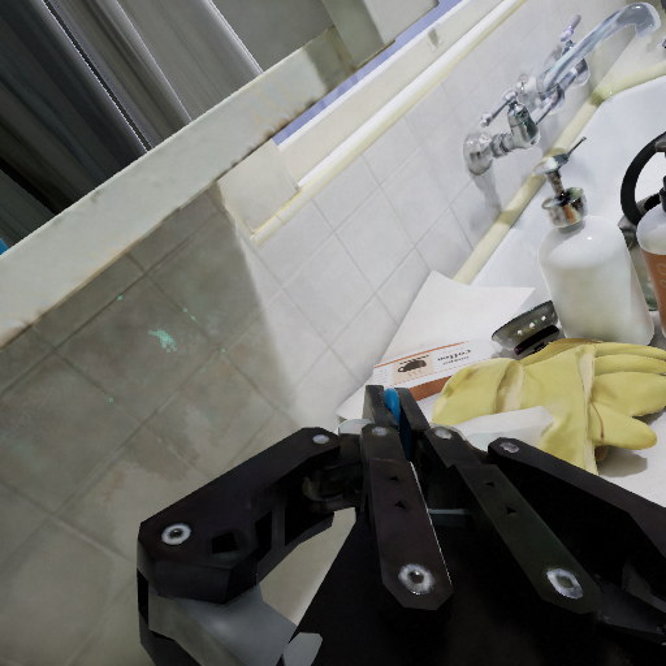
[request] How far in front of the tool tip does the sink strainer at (523,340) sit along the approach axis, ignoring sideways offset in cm? Just the number.
[reply] 25.1
[request] How distant is the white soap pump bottle at (596,256) from the gripper fingertips in cm? Just the number.
[reply] 27.8
[request] Which way, and how far, should the hand shift sideways to be centered on the sink strainer at (523,340) in cm? Just the number. Count right as positive.
[reply] +19.0
